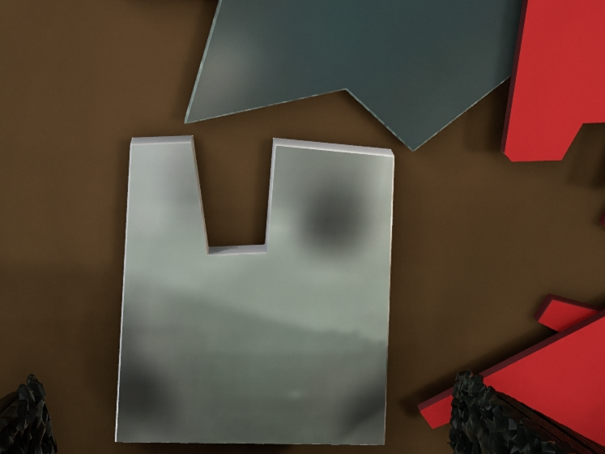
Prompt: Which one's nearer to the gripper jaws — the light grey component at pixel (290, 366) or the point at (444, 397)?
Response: The jaws are nearer to one of the light grey component at pixel (290, 366) and the point at (444, 397), namely the light grey component at pixel (290, 366).

